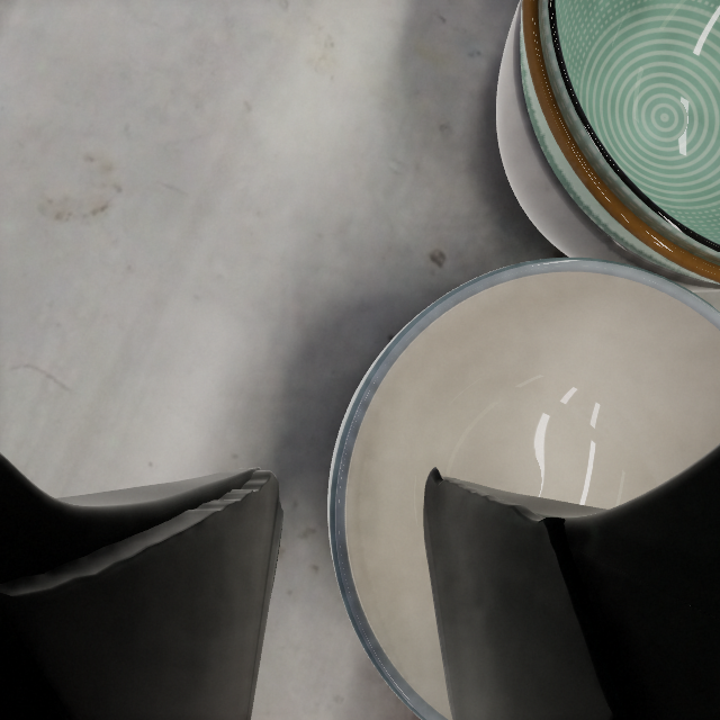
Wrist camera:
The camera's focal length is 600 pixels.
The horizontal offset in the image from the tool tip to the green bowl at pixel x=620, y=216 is 6 centimetres right.
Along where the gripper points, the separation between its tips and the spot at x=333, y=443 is 5 centimetres.
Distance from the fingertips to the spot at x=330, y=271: 9 centimetres.
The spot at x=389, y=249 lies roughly 10 centimetres from the fingertips.
